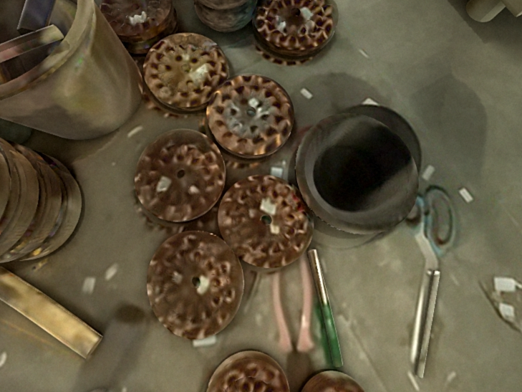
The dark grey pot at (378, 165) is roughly 15.7 cm across.
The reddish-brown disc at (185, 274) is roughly 12.1 cm across.
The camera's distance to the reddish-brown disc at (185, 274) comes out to 31.7 cm.
